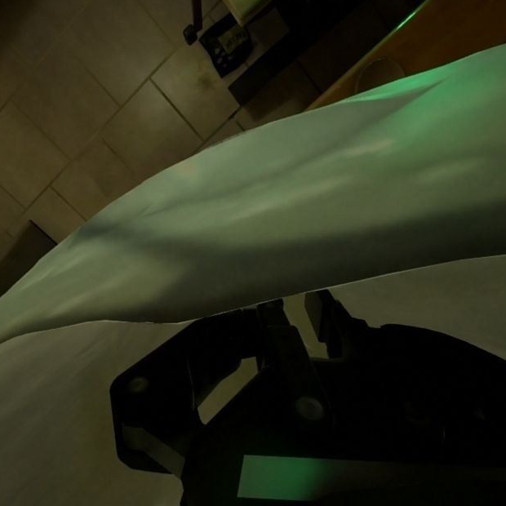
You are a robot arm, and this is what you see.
### What is the vertical displacement of the spot at pixel (x=249, y=7) from the gripper axis in the tool frame (centimetres)? Roughly is fine.
up by 28 centimeters

### I'd like the distance from the camera to the spot at pixel (x=249, y=7). (Unit: centimetres) Roughly is fine.
39 centimeters

### What is the lateral distance, with direction, from the gripper tips to the spot at pixel (x=249, y=7) (centimetres)? Roughly is fine.
left by 2 centimeters

